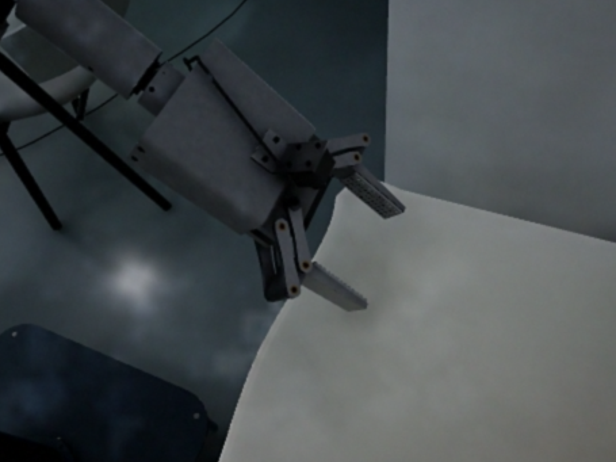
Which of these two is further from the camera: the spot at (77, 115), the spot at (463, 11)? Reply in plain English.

Between the spot at (77, 115) and the spot at (463, 11), the greater distance from the camera belongs to the spot at (77, 115).

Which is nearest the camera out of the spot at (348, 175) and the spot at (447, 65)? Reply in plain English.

Looking at the spot at (348, 175) and the spot at (447, 65), what sits nearer the lens is the spot at (348, 175).

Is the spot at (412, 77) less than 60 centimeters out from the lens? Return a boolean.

False

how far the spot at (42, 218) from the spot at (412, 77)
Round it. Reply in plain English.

In the real scene, the spot at (42, 218) and the spot at (412, 77) are separated by 117 centimeters, point to point.

